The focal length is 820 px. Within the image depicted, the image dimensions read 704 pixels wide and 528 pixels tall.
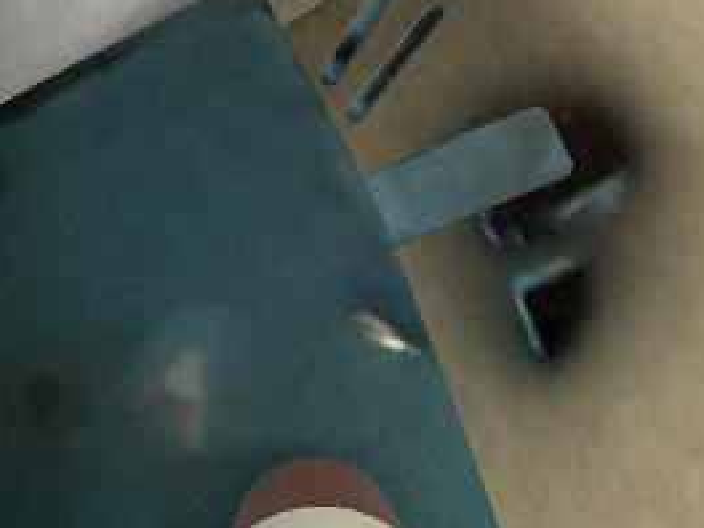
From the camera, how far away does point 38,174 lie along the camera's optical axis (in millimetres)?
235

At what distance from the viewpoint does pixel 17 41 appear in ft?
0.992

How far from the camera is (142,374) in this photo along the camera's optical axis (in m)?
0.245

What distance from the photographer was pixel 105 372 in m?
0.244

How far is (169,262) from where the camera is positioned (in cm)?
24.2

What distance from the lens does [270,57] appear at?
23.7cm

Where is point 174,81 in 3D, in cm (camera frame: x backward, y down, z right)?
(-23.5, -5.5, -5.1)

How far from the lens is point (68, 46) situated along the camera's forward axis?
1.002ft

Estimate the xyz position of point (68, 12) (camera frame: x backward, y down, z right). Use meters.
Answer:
(-0.303, -0.102, -0.109)

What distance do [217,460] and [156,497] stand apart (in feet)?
0.079

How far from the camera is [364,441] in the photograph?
25.3 cm

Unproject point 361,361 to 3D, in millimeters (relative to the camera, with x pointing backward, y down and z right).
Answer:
(-250, 30, 3)

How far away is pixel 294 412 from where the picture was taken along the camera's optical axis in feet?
0.821
